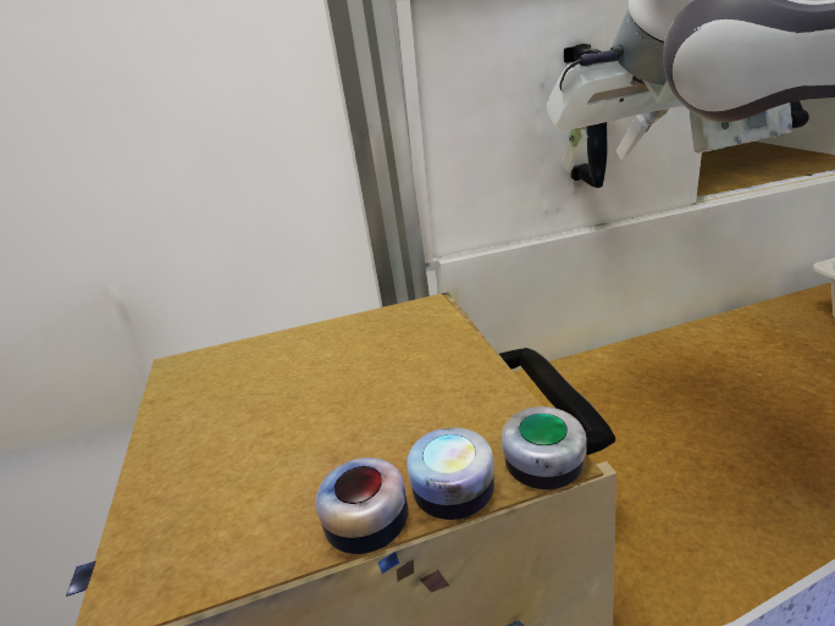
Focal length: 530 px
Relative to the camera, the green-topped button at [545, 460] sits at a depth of 42.8 centimetres.
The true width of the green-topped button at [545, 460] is 7.0 centimetres.
